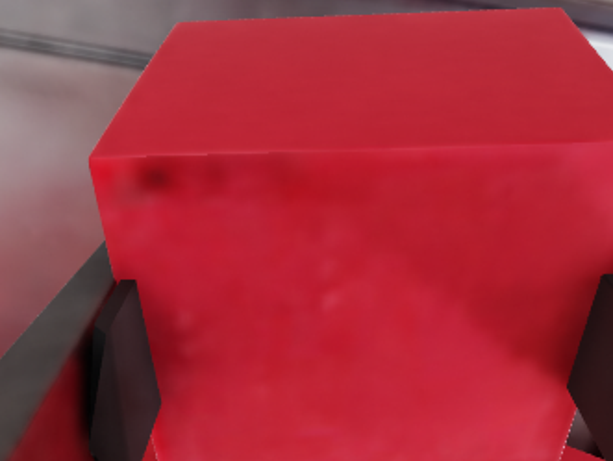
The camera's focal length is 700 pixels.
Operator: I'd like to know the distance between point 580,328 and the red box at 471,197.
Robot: 3.0 centimetres.
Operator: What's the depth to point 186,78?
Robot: 9.5 centimetres.
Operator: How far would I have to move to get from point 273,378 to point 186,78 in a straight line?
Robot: 4.5 centimetres.
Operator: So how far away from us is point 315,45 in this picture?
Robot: 10.4 centimetres.
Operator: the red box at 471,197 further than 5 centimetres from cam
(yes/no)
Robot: Yes.
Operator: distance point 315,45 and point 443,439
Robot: 6.5 centimetres.
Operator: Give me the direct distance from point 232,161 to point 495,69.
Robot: 4.0 centimetres.
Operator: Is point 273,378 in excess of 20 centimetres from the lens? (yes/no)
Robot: No.
